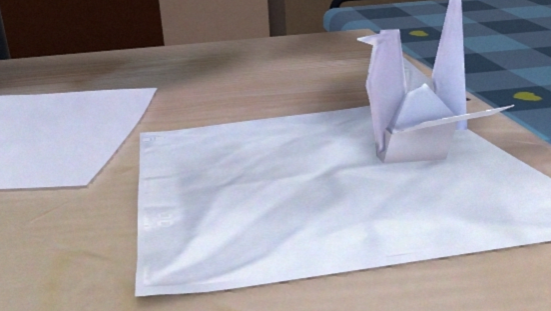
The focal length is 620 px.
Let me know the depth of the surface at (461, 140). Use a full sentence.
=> The surface at (461, 140) lies at roughly 15.4 inches from the camera.
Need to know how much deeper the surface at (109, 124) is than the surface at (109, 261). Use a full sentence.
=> From the camera, the surface at (109, 124) is more distant than the surface at (109, 261) by 7.1 inches.
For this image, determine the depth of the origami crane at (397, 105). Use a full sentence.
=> Relative to the camera, the origami crane at (397, 105) sits at a depth of 13.6 inches.
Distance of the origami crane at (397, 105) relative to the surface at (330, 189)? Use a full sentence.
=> The origami crane at (397, 105) lies at a distance from the surface at (330, 189) of about 2.4 inches.
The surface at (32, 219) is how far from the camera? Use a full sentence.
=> The camera sees the surface at (32, 219) at a depth of 12.8 inches.
